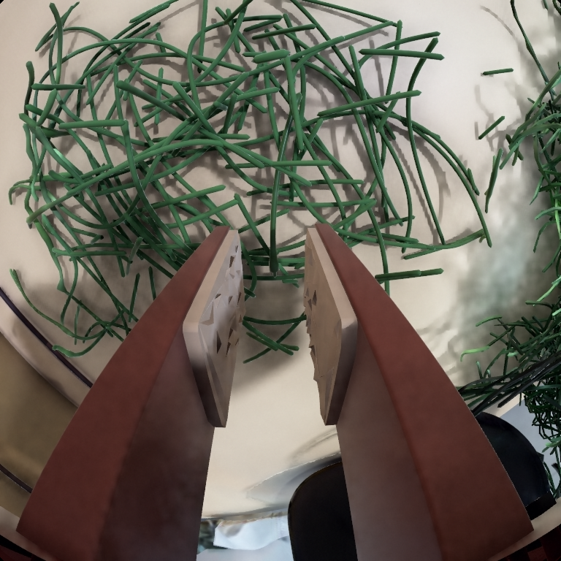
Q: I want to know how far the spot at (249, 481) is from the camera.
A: 22.6 centimeters from the camera.
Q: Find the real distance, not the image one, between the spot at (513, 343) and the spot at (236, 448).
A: They're about 20.7 centimeters apart.
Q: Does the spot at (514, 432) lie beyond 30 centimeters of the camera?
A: Nope.
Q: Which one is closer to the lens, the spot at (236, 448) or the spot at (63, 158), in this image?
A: That would be the spot at (63, 158).
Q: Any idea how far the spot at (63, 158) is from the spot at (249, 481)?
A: roughly 29.9 centimeters
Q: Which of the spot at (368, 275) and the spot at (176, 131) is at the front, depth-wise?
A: The spot at (368, 275) is the nearer one.
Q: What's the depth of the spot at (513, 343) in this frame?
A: I'd estimate 10.4 centimeters.
